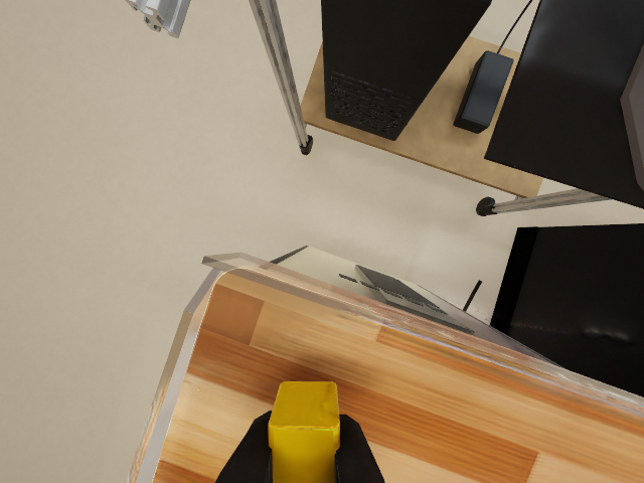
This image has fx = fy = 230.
Input: Work out how much farther the spot at pixel (551, 331) lies from the camera than the yellow block located at (310, 409) does. (in cm) No need to be exact.
Output: Roughly 40 cm
Input: Work out how much farther the spot at pixel (417, 101) lies from the camera than the spot at pixel (627, 149) does. (in cm) No need to be exact.
Output: Roughly 25 cm
Input: Work out how much farther the spot at pixel (626, 360) lies from the camera than the spot at pixel (276, 390) does. (in cm) No need to be exact.
Output: Roughly 23 cm
Input: Work out how much farther the spot at pixel (565, 197) lies from the camera than the spot at pixel (430, 370) does. (in cm) No need to be exact.
Output: Roughly 26 cm
Input: How far apart, point to point, are the spot at pixel (417, 101) and the yellow block located at (310, 409) in cm? No need to be exact.
Output: Roughly 40 cm
